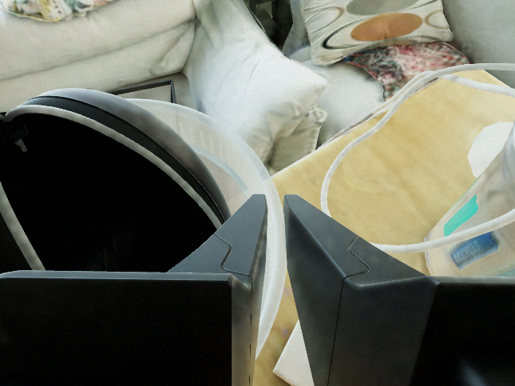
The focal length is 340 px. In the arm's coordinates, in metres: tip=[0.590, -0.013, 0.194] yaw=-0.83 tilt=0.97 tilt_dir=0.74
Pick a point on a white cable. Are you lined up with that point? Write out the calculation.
White cable: pixel (511, 92)
Where the gripper would land if it went straight down: (256, 303)
Offset right in the picture ~ 0.119 m
Offset up in the picture ~ 0.072 m
Picture right, in the arm's axes = (cos(yaw), sin(yaw)) = (cos(-0.83), sin(-0.83)) = (0.675, -0.738)
Picture up, in the arm's axes = (-sin(yaw), cos(yaw)) = (0.738, 0.675)
Move = offset right * picture right + offset up * picture up = 0.119 * (0.675, -0.738) + 0.072 * (0.738, 0.675) = (0.133, -0.039) m
New position = tip + move = (0.590, -0.013) + (0.133, -0.039) = (0.723, -0.052) m
Length of the move = sqrt(0.133**2 + (-0.039)**2) = 0.139 m
Lined up (within 0.02 m)? 0.139 >= 0.02, so no
